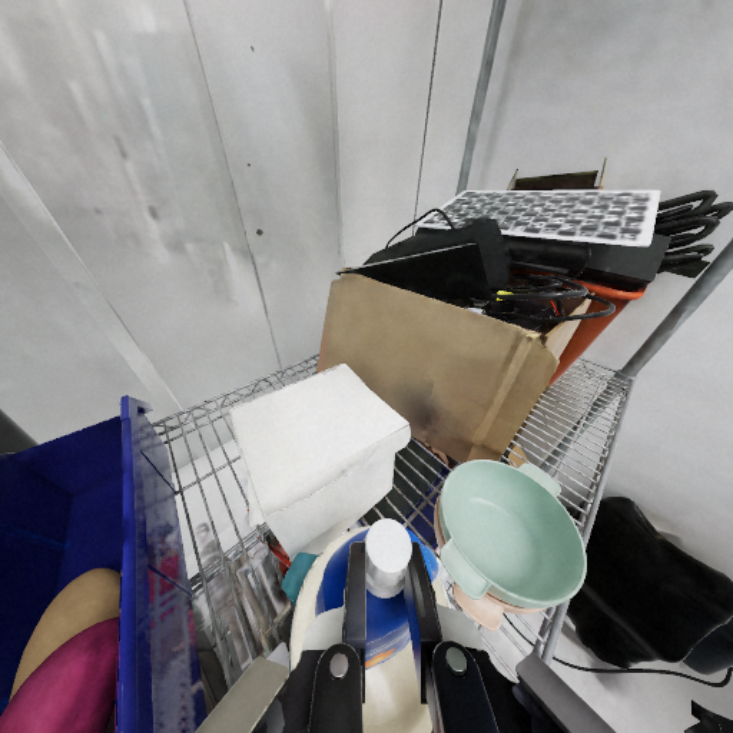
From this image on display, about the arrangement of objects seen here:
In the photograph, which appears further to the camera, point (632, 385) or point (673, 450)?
point (673, 450)

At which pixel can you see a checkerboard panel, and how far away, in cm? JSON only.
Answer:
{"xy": [637, 225], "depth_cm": 28.6}

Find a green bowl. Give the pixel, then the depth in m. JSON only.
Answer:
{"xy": [486, 527], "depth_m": 0.256}

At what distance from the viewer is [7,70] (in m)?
0.456

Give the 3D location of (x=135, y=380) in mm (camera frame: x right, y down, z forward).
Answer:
(-816, 48, 820)

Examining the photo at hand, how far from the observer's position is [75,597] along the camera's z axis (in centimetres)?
18.8

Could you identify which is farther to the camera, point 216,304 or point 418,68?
point 216,304

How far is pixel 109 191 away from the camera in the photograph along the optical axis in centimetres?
60.2

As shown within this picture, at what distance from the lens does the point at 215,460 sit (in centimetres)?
112.8

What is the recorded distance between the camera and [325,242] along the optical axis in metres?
1.080

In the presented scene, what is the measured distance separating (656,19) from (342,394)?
0.784m

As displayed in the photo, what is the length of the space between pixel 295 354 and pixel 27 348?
0.821 m

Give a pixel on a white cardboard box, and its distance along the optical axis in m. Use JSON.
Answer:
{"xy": [351, 434], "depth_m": 0.221}

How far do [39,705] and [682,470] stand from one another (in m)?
1.053

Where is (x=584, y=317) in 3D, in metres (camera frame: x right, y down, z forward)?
(0.221, -0.050, 0.235)

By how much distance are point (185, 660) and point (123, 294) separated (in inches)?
36.02

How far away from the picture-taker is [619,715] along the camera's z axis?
59.1 cm

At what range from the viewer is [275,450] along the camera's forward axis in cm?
20.7

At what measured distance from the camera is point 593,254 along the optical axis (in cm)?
36.1
